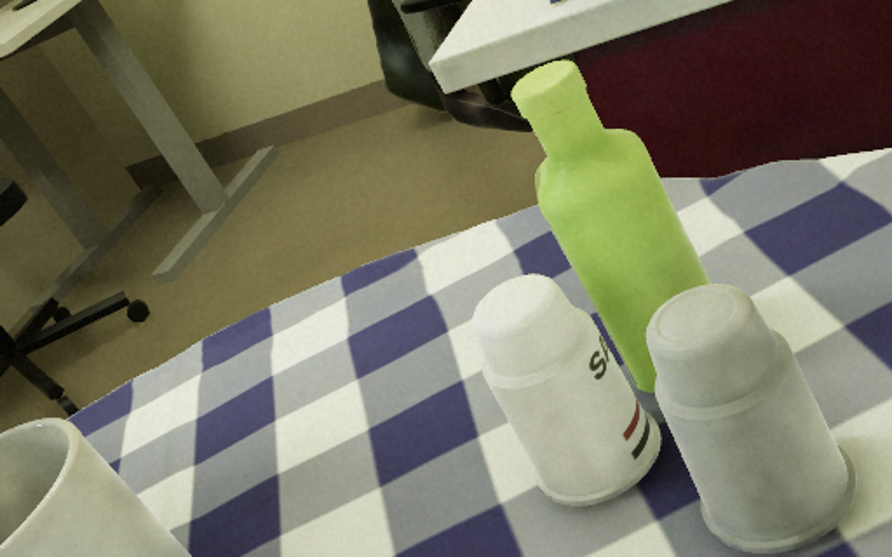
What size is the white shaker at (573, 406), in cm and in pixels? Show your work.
True size ≈ 7.7 cm
Opposite edges: (509, 280), (618, 494)
Apparent size = √((618 − 509)² + (494 − 280)²) = 240 px
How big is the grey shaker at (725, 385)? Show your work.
True size ≈ 7.8 cm
Opposite edges: (679, 293), (805, 544)
Apparent size = √((805 − 679)² + (544 − 293)²) = 281 px
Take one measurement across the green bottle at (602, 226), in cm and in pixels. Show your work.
True size ≈ 3.8 cm
Opposite edges: (561, 247), (667, 194)
Apparent size = √((667 − 561)² + (247 − 194)²) = 119 px
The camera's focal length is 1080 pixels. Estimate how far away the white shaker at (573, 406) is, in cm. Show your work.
Distance from the camera = focal length × true size ÷ apparent size = 1080 × 7.7 ÷ 240 = 34.6 cm
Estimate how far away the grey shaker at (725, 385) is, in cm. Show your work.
Distance from the camera = focal length × true size ÷ apparent size = 1080 × 7.8 ÷ 281 = 30.0 cm
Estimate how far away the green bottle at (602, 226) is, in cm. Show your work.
Distance from the camera = focal length × true size ÷ apparent size = 1080 × 3.8 ÷ 119 = 34.5 cm
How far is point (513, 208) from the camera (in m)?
2.30
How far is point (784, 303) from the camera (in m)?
0.39
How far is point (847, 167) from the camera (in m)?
0.43
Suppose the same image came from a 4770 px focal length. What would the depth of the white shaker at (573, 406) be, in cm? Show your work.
Distance from the camera = focal length × true size ÷ apparent size = 4770 × 7.7 ÷ 240 = 153.0 cm
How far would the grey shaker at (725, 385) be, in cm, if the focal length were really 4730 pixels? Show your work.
Distance from the camera = focal length × true size ÷ apparent size = 4730 × 7.8 ÷ 281 = 131.3 cm
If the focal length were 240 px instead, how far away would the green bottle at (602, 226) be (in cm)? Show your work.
Distance from the camera = focal length × true size ÷ apparent size = 240 × 3.8 ÷ 119 = 7.7 cm
